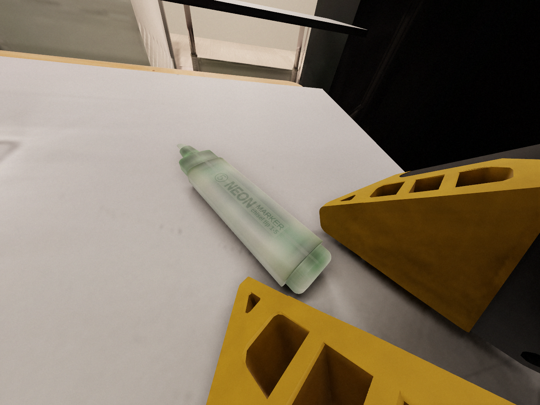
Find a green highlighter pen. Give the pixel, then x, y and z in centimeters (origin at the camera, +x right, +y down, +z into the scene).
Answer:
(272, 238), at (0.1, 1.4, 7.1)

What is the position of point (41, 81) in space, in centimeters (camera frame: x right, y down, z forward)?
(-20.7, -10.9, 15.8)

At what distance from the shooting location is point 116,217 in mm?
83

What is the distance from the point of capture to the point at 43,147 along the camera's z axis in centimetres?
10.6

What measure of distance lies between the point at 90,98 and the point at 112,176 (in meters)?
0.113

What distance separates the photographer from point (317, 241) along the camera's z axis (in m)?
0.072

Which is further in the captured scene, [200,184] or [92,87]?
[92,87]

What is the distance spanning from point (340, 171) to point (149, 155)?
5.24 inches

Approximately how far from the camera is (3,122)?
11.6cm

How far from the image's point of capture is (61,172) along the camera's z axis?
0.096 m

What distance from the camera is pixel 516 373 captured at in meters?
0.064

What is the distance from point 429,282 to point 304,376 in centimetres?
6.3

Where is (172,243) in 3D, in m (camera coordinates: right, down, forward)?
(-0.044, 0.018, 0.079)

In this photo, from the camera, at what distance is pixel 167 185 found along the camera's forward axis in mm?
100

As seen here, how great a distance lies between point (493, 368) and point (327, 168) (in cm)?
11.6

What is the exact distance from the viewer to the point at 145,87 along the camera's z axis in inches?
7.10

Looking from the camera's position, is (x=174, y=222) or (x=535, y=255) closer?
(x=535, y=255)
